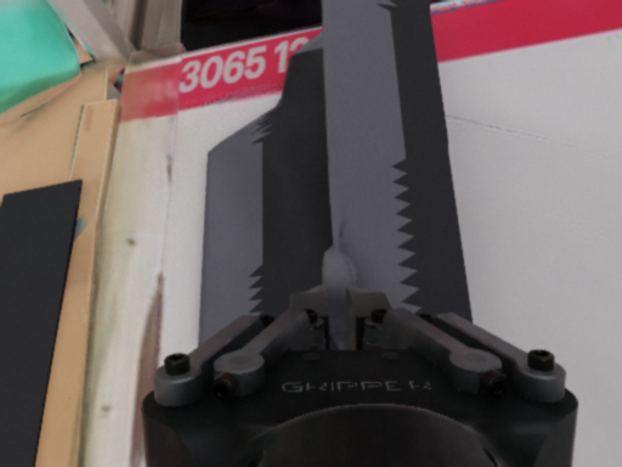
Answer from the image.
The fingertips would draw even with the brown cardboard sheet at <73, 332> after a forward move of 0.175 m.
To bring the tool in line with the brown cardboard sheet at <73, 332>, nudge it left.
